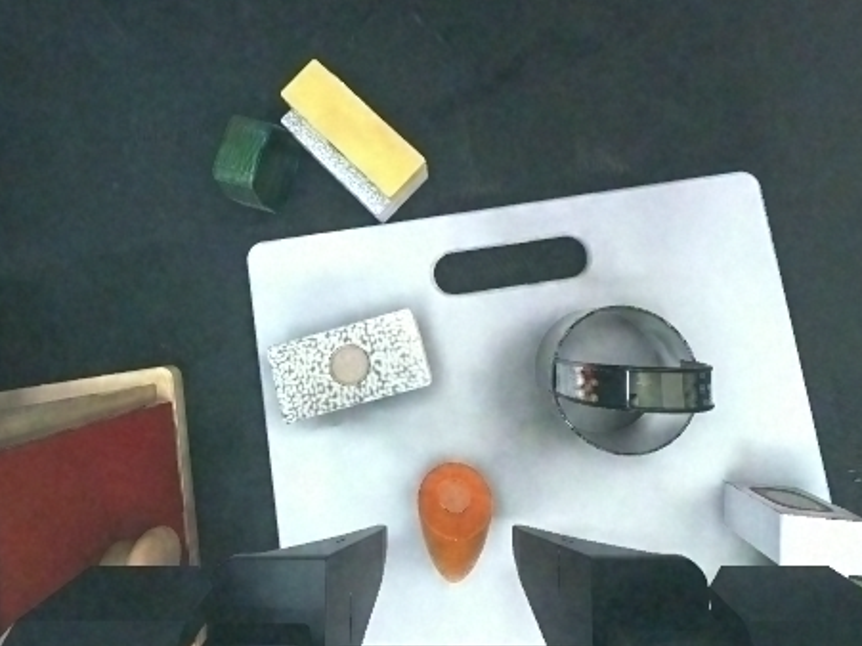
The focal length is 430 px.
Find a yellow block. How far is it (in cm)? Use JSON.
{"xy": [331, 106], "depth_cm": 20.5}
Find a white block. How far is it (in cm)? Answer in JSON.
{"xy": [830, 536], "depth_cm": 17.4}
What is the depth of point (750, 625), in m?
0.083
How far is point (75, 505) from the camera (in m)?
0.154
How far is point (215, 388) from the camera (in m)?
0.226
